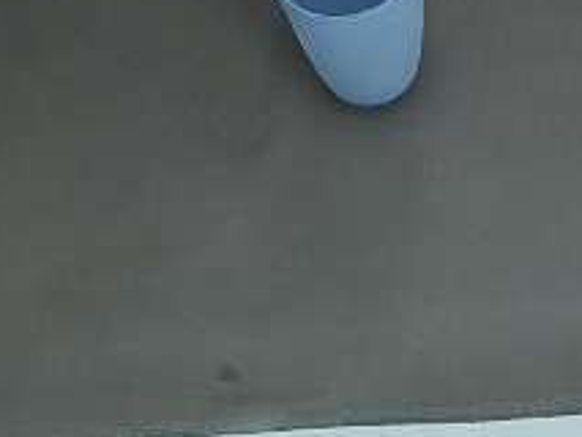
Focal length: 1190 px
[request] Pixel <575, 214> is how far from the camera, in centimetres? Answer in a sentence.
[reply] That's 64.6 centimeters.
[request] Pixel <219, 184> is how far from the camera, in centimetres? Answer in a sentence.
[reply] That's 69.6 centimeters.
[request] Pixel <460, 17> is how far from the camera, in centimetres? Answer in a sentence.
[reply] That's 71.6 centimeters.
[request] Pixel <187, 195> is how far from the camera, in centimetres? Answer in a sentence.
[reply] That's 69.7 centimeters.
[request] Pixel <528, 279> is how far from the camera, in centimetres? Answer in a sentence.
[reply] That's 63.5 centimeters.
[request] Pixel <370, 116> is how far from the camera, in centimetres? Answer in a sentence.
[reply] That's 69.7 centimeters.
